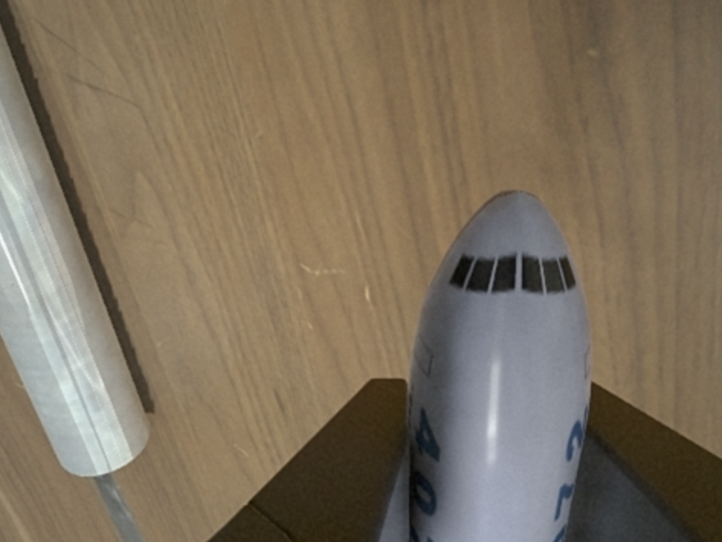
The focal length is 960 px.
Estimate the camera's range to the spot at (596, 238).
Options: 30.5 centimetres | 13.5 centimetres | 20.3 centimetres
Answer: 30.5 centimetres
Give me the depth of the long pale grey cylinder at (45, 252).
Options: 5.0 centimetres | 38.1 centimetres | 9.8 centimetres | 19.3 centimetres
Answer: 38.1 centimetres
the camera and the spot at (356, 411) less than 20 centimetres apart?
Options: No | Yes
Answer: Yes
